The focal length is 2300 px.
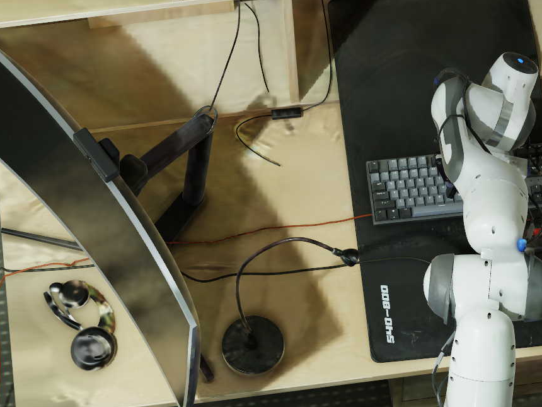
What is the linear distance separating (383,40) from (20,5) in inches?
32.32

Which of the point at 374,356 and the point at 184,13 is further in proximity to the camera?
the point at 184,13

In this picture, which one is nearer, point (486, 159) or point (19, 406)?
point (486, 159)

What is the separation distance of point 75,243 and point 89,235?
229 mm

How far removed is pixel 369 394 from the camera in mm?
5155

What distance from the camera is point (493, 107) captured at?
4.118 meters

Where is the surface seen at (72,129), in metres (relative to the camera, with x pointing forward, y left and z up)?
(4.000, 0.345, 0.128)

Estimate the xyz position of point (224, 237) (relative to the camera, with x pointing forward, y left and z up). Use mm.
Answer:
(4499, 92, -67)

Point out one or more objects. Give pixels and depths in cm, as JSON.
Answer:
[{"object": "black gooseneck desk lamp", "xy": [254, 334], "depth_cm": 439.4}]

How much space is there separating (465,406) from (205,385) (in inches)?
28.07

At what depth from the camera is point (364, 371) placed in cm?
437.6

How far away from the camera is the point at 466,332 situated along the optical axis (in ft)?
12.493

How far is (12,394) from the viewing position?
5.190 m

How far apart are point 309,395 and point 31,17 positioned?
136.5 centimetres

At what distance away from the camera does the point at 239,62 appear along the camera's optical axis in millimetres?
4630

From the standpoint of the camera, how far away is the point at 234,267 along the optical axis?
447.2 centimetres

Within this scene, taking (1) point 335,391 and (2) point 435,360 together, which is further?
(1) point 335,391

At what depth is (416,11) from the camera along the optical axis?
15.271 ft
